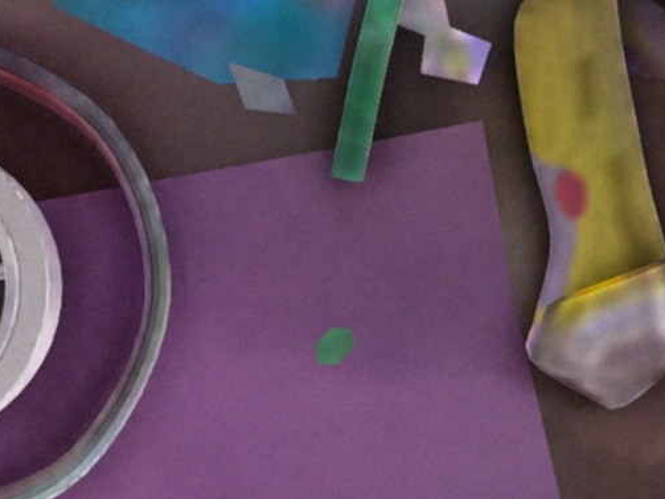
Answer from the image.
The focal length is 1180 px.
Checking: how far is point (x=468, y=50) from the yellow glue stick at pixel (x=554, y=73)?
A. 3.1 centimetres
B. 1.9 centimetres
B
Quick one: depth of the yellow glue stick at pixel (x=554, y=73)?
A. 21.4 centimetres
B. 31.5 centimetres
A
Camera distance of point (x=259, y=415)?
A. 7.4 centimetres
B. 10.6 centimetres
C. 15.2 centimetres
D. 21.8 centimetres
D
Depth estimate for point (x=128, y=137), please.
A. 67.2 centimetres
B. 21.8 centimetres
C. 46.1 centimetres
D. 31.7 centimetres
B
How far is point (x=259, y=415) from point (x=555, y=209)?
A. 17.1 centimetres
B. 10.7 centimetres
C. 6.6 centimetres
C
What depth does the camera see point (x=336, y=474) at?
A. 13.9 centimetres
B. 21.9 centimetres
B
